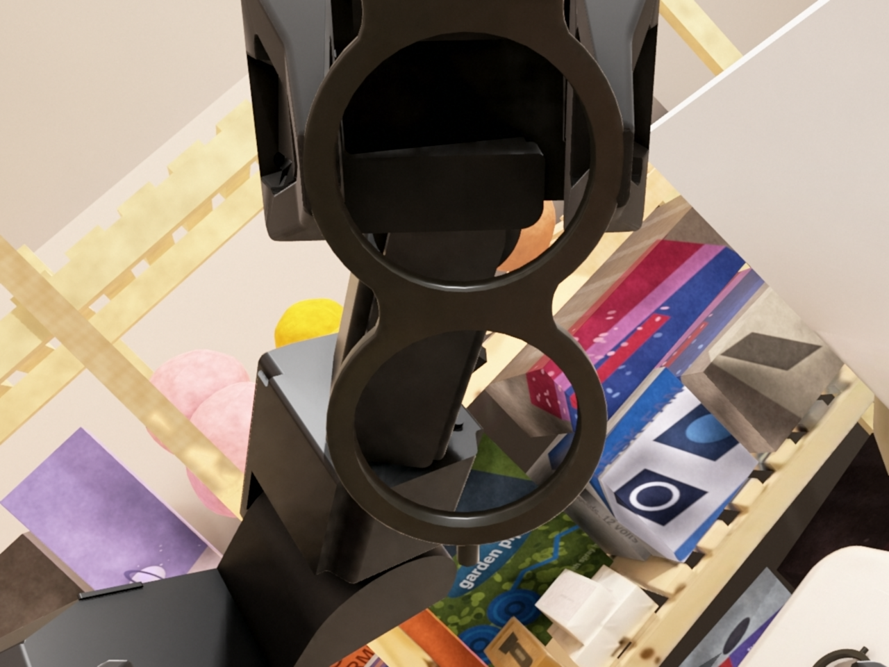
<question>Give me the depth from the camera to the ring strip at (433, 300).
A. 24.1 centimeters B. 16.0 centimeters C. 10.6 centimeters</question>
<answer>B.</answer>
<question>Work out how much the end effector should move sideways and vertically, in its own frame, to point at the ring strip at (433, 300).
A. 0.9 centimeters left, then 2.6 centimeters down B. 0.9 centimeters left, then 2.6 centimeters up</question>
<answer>B.</answer>
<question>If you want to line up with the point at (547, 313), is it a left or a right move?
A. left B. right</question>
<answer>B.</answer>
